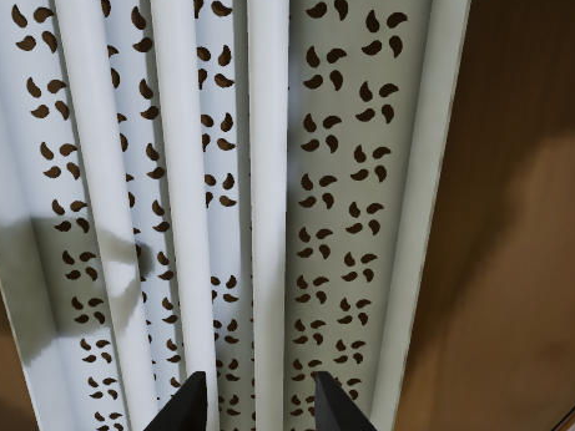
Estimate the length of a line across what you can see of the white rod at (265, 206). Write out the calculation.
Physical size ≈ 1.6 cm
Opposite edges: (252, 206), (285, 206)
Apparent size = 285 − 252 = 33 px
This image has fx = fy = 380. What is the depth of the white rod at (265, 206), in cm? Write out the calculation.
Distance = focal length × physical size / apparent size = 380 × 1.6 / 33 = 18.4 cm
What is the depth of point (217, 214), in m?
0.198
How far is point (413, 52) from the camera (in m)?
0.171
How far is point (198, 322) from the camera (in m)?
0.203
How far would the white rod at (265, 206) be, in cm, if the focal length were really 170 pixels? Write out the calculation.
Distance = focal length × physical size / apparent size = 170 × 1.6 / 33 = 8.2 cm
